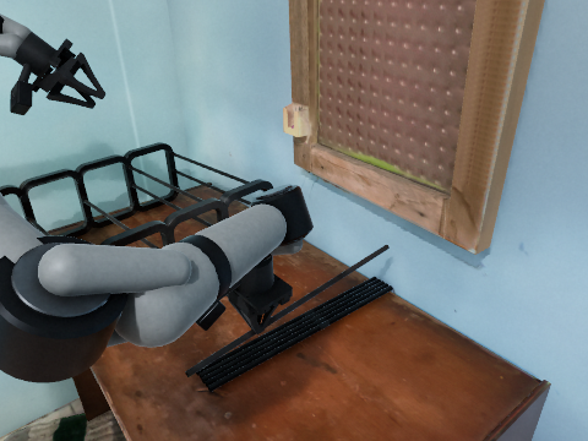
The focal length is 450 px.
What is the Euclidean distance between the small beige holder seen at (x=297, y=129) and the surface at (x=15, y=282) in millimetres? Tell me briefly.
Answer:
About 769 millimetres, straight-line.
What is the Euclidean distance between the surface at (x=23, y=42) and the black rod seen at (x=288, y=309) in millimetres? Tell me briefly.
Answer:
About 615 millimetres, straight-line.
What is the Euclidean distance between the surface at (x=76, y=354) and the surface at (x=369, y=281) in millimetres? Tell me briefly.
Answer:
About 804 millimetres, straight-line.
What is the Euclidean distance between the surface at (x=422, y=60) and the surface at (x=82, y=363) in millimetres? Tell me briefly.
Answer:
About 666 millimetres, straight-line.
Give the depth of the surface at (x=82, y=363) relative to the camera. I need it in millimetres. Answer in a sentence.
Answer:
I'd say 311 millimetres.
Need to know the nearer one: the small beige holder seen at (x=297, y=129) or the surface at (x=422, y=60). Tell me briefly.
Answer:
Should be the surface at (x=422, y=60).
How far is the surface at (x=369, y=281) from where the picture was taken in millimetres? Tell me briefly.
Answer:
1033 millimetres.
